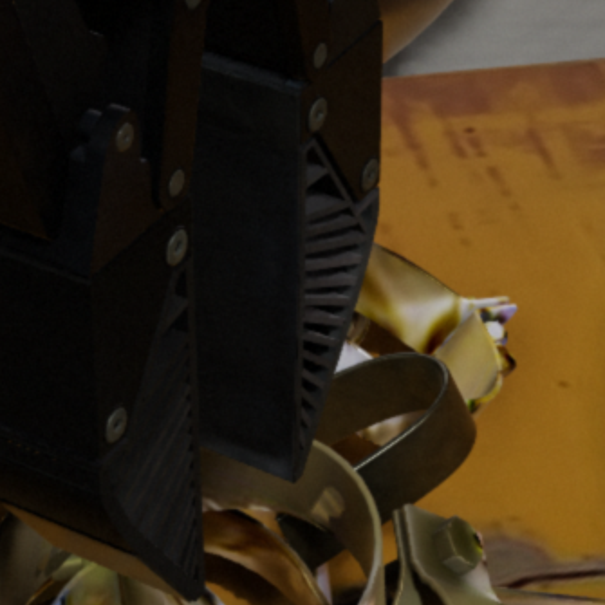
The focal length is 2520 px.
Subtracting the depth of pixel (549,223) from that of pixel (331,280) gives -266 mm.
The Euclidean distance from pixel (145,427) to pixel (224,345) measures 48 mm.
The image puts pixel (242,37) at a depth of 358 mm.
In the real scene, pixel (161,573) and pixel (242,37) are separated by 78 mm, point to point.
